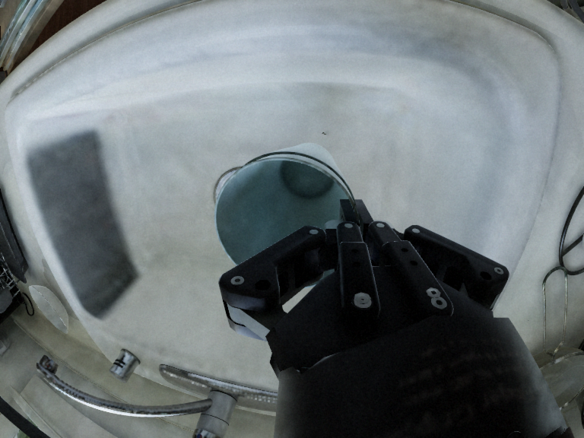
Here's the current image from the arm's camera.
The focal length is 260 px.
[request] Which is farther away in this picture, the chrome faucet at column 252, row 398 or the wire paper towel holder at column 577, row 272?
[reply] the chrome faucet
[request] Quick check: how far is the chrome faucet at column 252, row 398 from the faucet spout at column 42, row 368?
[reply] 29.0 centimeters
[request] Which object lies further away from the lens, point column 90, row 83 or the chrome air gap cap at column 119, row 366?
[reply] the chrome air gap cap at column 119, row 366
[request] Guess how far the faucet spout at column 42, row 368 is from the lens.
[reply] 16.0 centimeters
